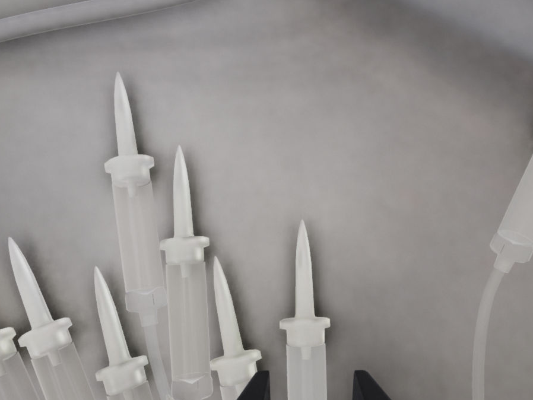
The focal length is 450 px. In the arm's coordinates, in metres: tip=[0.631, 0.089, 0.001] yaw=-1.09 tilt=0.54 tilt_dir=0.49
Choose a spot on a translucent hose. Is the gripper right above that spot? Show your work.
Translucent hose: at (83, 15)
Where the gripper would land: (310, 377)
Error right in the picture ≈ -0.071 m
Error up in the picture ≈ 0.109 m
Picture right, in the arm's axes = (cos(yaw), sin(yaw)) = (cos(-1.09), sin(-1.09)) = (0.462, -0.887)
Picture up, in the arm's axes = (-sin(yaw), cos(yaw)) = (0.887, 0.462)
Move = error right × picture right + error up × picture up = -0.071 × (0.462, -0.887) + 0.109 × (0.887, 0.462) = (0.064, 0.113) m
Goal = tip + move = (0.631, 0.089) + (0.064, 0.113) = (0.695, 0.202) m
Distance to move = √(0.064² + 0.113²) = 0.130 m
Lined up (within 0.02 m)? 0.130 ≥ 0.02, so no
